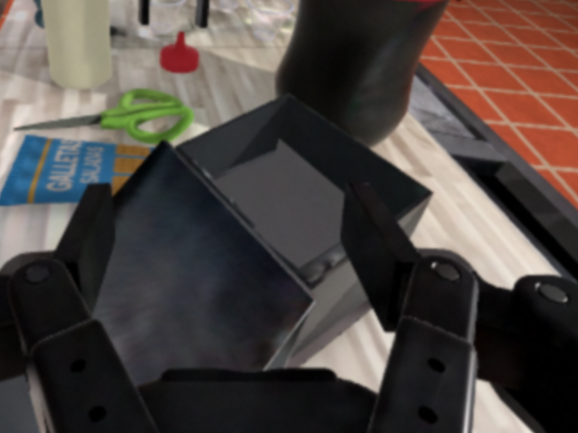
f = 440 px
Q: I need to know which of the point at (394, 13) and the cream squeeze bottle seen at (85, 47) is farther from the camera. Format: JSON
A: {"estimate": "cream squeeze bottle seen at (85, 47)"}
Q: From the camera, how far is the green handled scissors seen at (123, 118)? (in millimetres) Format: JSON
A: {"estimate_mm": 317}
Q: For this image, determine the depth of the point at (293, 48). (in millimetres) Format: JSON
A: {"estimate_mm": 313}
